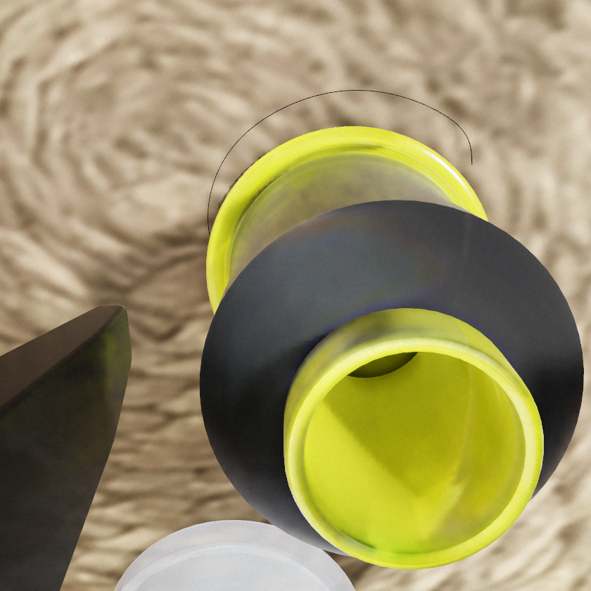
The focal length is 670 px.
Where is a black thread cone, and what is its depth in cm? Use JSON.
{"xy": [333, 376], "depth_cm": 7.2}
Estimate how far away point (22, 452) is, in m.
0.07
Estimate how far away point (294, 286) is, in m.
0.08
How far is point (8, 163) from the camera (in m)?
0.15
